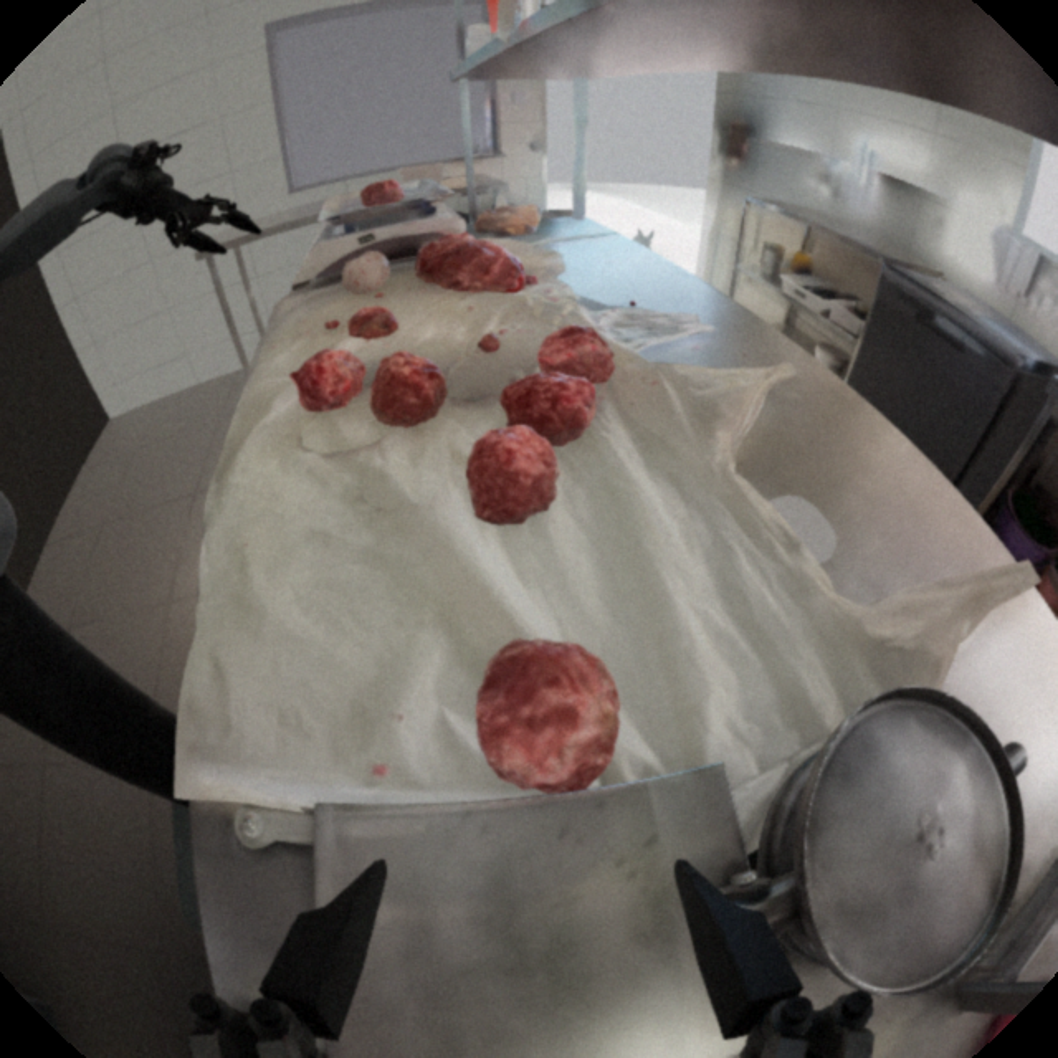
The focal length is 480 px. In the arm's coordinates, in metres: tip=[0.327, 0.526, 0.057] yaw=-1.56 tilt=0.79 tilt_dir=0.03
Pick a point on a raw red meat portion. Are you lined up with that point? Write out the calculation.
Raw red meat portion: pixel (531, 693)
Spot straight below the gripper: (533, 865)
Offset right in the picture: about 0.000 m
Offset up in the picture: about 0.079 m
Picture right, in the arm's axes = (cos(yaw), sin(yaw)) = (cos(-1.56), sin(-1.56)) = (0.011, -1.000)
Picture up, in the arm's axes = (-sin(yaw), cos(yaw)) = (1.000, 0.011)
Move = offset right * picture right + offset up * picture up = 0.000 * (0.011, -1.000) + 0.079 * (1.000, 0.011) = (0.079, 0.001) m
Goal = tip + move = (0.327, 0.526) + (0.079, 0.001) = (0.406, 0.527) m
Length of the move = sqrt(0.079^2 + 0.001^2) = 0.079 m
Lined up (within 0.02 m)? 0.079 >= 0.02, so no
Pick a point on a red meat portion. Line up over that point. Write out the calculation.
Red meat portion: pixel (394, 394)
Spot straight below the gripper: (533, 865)
Offset right in the picture: about -0.122 m
Offset up in the picture: about 0.352 m
Picture right, in the arm's axes = (cos(yaw), sin(yaw)) = (cos(-1.56), sin(-1.56)) = (0.011, -1.000)
Picture up, in the arm's axes = (-sin(yaw), cos(yaw)) = (1.000, 0.011)
Move = offset right * picture right + offset up * picture up = -0.122 * (0.011, -1.000) + 0.352 * (1.000, 0.011) = (0.351, 0.126) m
Goal = tip + move = (0.327, 0.526) + (0.351, 0.126) = (0.678, 0.652) m
Length of the move = sqrt(0.351^2 + 0.126^2) = 0.373 m
Already lined up (within 0.02 m)? 0.373 >= 0.02, so no
